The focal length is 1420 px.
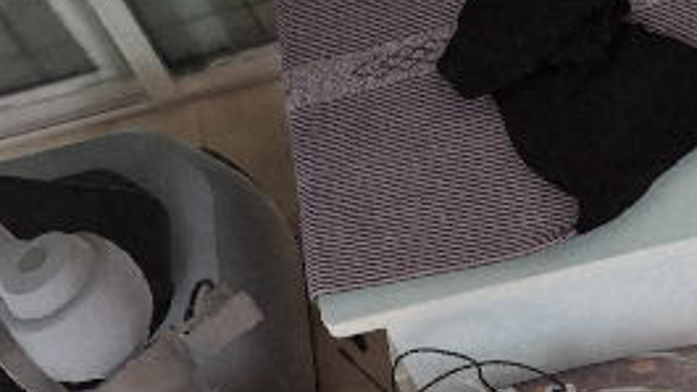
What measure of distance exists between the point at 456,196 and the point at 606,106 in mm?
152

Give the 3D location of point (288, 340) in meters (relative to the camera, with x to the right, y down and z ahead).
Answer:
(-0.076, 0.183, 1.803)

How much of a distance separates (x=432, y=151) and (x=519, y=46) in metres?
0.122

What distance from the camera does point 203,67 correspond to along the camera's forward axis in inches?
87.93

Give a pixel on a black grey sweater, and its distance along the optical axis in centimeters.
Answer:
(453,46), 128.8 centimeters

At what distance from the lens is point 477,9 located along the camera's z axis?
4.307ft

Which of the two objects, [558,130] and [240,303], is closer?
[240,303]

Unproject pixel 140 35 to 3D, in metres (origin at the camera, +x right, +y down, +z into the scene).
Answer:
(-0.309, -0.239, 2.135)

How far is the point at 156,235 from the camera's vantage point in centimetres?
172.5

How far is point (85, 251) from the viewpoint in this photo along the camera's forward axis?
92.3cm

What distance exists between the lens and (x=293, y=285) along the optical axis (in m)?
1.896

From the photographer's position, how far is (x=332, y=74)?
1.330 meters

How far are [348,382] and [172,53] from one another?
60.1 cm

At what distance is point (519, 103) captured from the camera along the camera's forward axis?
4.110 ft

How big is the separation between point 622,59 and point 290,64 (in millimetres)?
314

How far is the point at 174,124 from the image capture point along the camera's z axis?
2258 millimetres
